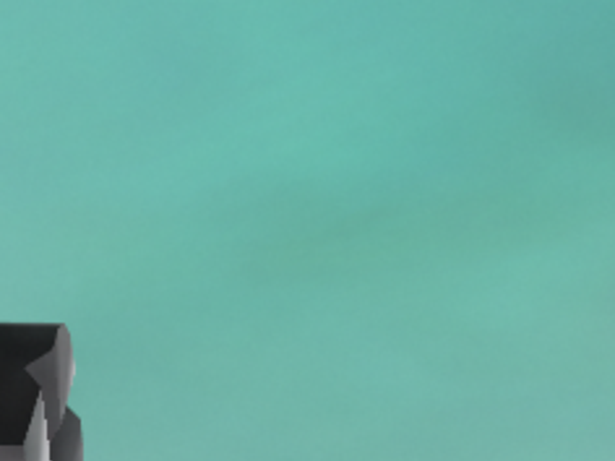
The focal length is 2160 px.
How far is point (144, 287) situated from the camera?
0.36 m

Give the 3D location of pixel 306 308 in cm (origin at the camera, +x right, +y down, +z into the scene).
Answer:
(0.0, 1.3, 37.0)

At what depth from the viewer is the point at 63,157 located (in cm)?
32.5

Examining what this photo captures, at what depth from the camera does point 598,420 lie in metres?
0.42

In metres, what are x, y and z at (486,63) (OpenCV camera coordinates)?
(0.026, -0.025, 0.319)

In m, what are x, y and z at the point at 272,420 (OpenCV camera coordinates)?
(-0.006, 0.035, 0.402)

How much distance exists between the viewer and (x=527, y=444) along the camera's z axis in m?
0.42

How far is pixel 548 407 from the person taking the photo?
0.41 metres

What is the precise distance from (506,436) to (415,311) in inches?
2.18

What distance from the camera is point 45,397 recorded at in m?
0.16

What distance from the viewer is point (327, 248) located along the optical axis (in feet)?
1.17

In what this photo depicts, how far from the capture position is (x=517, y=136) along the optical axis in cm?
33.6

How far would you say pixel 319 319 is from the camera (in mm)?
374
